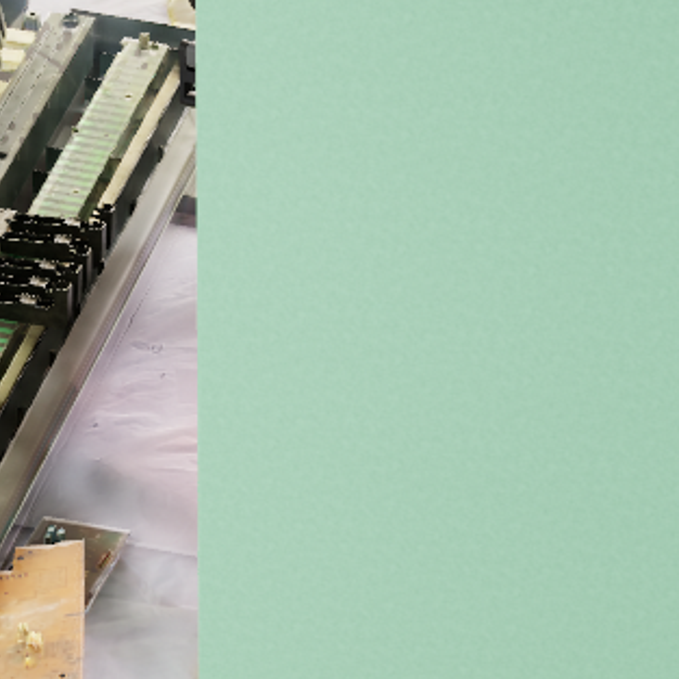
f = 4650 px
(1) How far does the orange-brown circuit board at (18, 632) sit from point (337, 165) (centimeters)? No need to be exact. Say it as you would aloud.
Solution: One hundred forty-one centimetres.
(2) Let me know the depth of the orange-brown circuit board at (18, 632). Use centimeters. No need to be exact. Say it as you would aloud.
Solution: Three hundred fifty-six centimetres.
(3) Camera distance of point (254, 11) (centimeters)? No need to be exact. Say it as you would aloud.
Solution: Two hundred seventeen centimetres.
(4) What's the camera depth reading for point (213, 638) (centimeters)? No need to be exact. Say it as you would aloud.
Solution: Two hundred thirty-nine centimetres.
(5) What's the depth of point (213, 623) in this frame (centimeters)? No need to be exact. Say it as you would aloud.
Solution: Two hundred thirty-nine centimetres.
